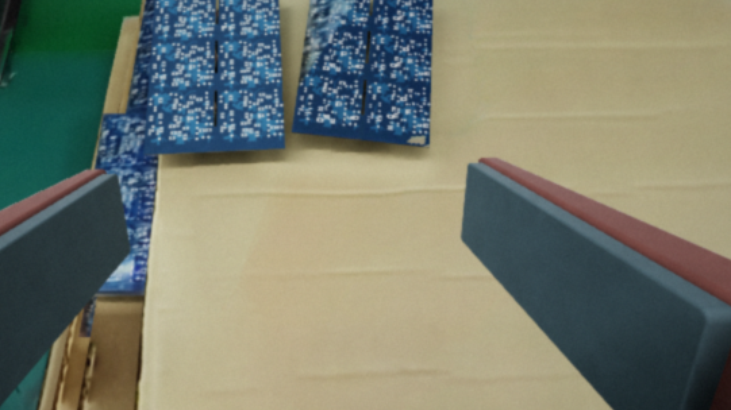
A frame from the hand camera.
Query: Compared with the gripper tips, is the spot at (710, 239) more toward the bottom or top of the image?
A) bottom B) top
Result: A
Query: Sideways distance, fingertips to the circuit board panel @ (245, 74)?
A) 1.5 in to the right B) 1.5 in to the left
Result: B
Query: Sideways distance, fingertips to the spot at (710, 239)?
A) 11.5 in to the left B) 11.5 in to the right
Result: B
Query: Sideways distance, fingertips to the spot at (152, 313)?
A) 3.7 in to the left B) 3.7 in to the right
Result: A
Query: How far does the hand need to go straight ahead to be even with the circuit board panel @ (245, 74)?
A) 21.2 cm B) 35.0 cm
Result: A
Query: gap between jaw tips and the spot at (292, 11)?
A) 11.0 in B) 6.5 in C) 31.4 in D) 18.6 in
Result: A
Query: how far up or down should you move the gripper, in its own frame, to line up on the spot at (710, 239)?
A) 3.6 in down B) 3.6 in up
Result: A
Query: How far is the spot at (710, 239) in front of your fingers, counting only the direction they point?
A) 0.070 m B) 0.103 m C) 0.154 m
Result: C
